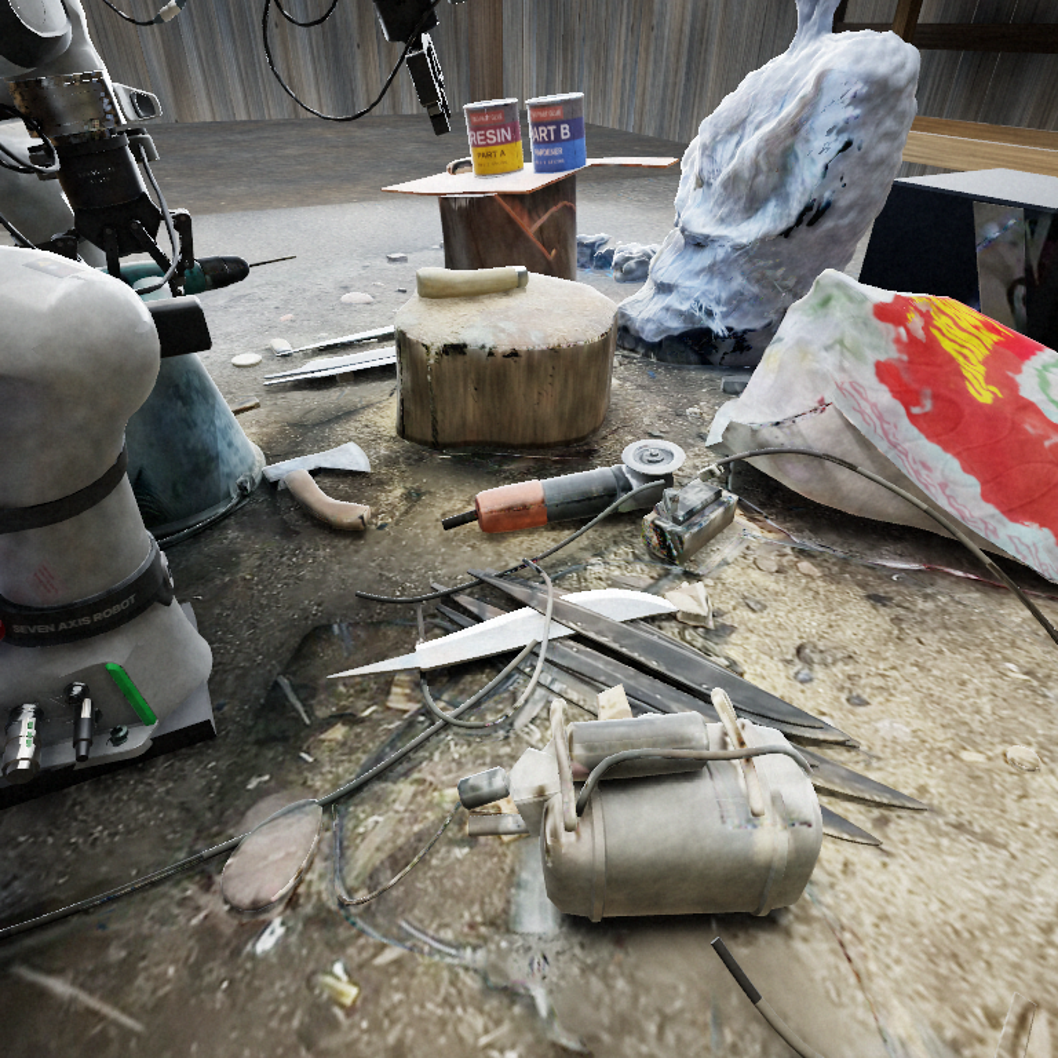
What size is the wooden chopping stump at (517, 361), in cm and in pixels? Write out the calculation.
True span ~ 30.6 cm
Edges: (396, 361), (613, 361)
Apparent span = 613 - 396 = 217 px
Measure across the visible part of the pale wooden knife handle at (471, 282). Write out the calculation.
True span ~ 17.0 cm
Edges: (416, 283), (528, 281)
Apparent span = sqrt((528 - 416)**2 + (283 - 281)**2) = 112 px
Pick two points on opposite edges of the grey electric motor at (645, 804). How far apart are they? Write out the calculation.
True span ~ 19.3 cm
Edges: (518, 809), (818, 799)
Apparent span = sqrt((818 - 518)**2 + (809 - 799)**2) = 300 px
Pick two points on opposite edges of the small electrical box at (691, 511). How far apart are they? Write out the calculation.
True span ~ 11.6 cm
Edges: (649, 547), (720, 487)
Apparent span = sqrt((720 - 649)**2 + (547 - 487)**2) = 93 px
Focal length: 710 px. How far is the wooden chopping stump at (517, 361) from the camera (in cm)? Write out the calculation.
Distance = focal length * true span / apparent span = 710 * 30.6 / 217 = 100.1 cm
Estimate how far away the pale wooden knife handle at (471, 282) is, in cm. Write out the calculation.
Distance = focal length * true span / apparent span = 710 * 17.0 / 112 = 107.8 cm
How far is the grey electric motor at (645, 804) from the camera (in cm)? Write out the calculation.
Distance = focal length * true span / apparent span = 710 * 19.3 / 300 = 45.7 cm
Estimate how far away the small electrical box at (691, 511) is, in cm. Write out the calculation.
Distance = focal length * true span / apparent span = 710 * 11.6 / 93 = 88.6 cm
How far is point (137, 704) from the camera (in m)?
0.585
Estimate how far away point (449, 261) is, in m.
1.330
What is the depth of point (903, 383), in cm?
78.4
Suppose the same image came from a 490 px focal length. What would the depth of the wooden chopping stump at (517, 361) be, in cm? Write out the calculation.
Distance = focal length * true span / apparent span = 490 * 30.6 / 217 = 69.1 cm
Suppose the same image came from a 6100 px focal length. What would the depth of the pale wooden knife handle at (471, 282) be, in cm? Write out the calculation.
Distance = focal length * true span / apparent span = 6100 * 17.0 / 112 = 925.9 cm
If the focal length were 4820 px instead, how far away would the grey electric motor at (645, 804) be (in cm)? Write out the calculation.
Distance = focal length * true span / apparent span = 4820 * 19.3 / 300 = 310.1 cm
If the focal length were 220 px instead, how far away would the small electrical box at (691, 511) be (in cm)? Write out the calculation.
Distance = focal length * true span / apparent span = 220 * 11.6 / 93 = 27.4 cm
